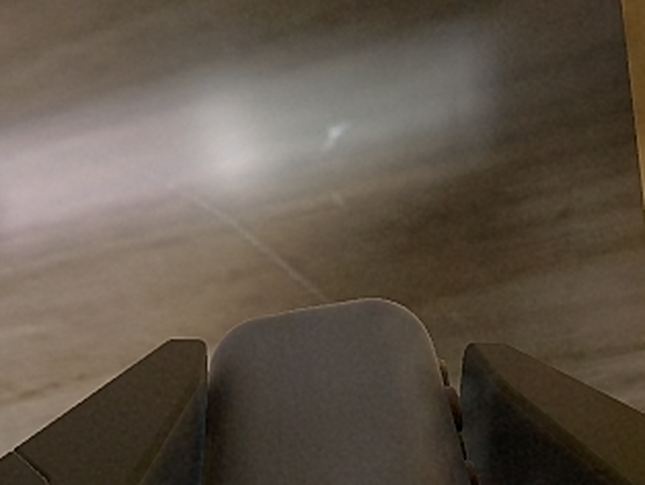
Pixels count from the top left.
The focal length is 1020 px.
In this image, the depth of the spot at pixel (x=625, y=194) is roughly 0.179 metres.
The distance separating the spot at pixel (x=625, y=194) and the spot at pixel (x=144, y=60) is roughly 0.086 metres.
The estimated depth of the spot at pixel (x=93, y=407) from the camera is 0.084 metres.
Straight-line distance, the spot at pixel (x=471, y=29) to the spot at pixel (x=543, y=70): 0.014 metres.
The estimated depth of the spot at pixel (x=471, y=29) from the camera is 0.172 metres.
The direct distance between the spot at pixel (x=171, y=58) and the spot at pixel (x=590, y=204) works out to 0.077 metres.
